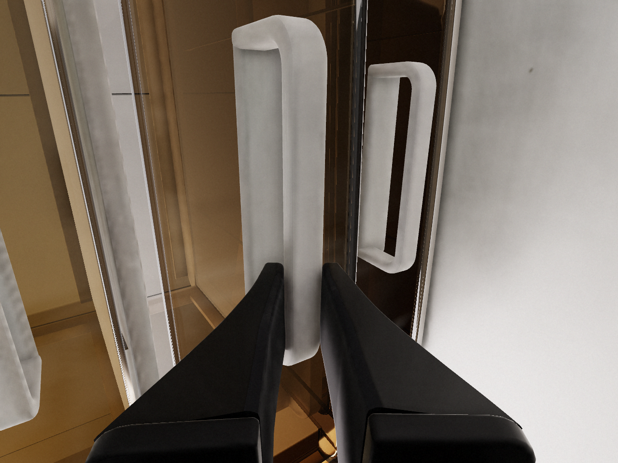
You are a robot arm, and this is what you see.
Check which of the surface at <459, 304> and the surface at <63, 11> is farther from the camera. The surface at <459, 304>, by depth.
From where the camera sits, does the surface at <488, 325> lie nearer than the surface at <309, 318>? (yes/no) No.
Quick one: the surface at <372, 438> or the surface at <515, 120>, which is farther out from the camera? The surface at <515, 120>, it's more distant.
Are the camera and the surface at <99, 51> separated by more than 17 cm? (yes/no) No.
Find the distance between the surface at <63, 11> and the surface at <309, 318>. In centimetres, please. I get 12.3 cm.
